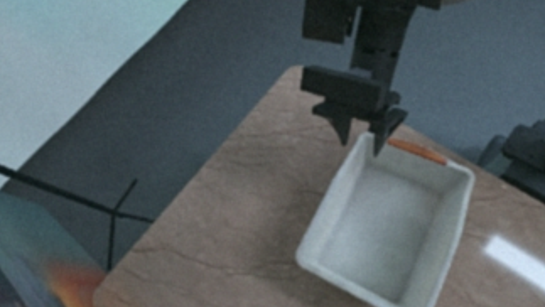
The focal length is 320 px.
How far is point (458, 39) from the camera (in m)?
1.579
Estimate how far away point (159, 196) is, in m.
1.540
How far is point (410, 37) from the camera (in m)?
1.624
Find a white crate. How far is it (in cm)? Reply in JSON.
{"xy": [393, 238], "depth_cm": 59.9}
